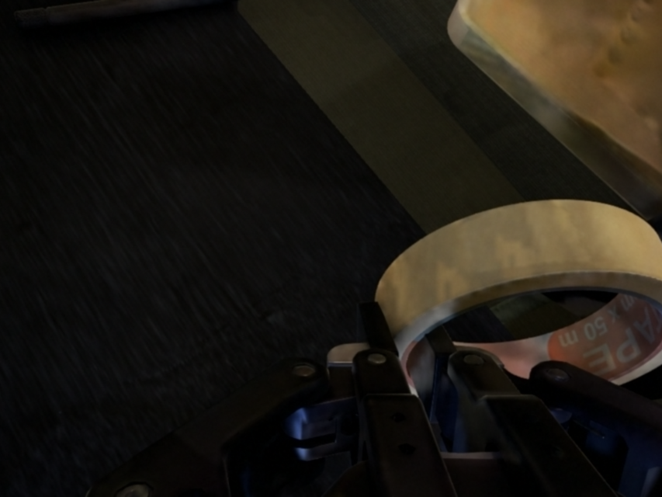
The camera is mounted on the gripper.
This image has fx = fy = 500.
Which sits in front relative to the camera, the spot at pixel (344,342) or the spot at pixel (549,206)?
The spot at pixel (549,206)
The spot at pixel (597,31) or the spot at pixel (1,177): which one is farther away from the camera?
The spot at pixel (597,31)
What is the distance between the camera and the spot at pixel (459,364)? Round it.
~12 cm
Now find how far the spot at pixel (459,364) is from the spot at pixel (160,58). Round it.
~22 cm
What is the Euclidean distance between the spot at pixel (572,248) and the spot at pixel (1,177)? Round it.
~23 cm
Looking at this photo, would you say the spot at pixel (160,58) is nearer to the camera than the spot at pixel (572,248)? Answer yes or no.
No
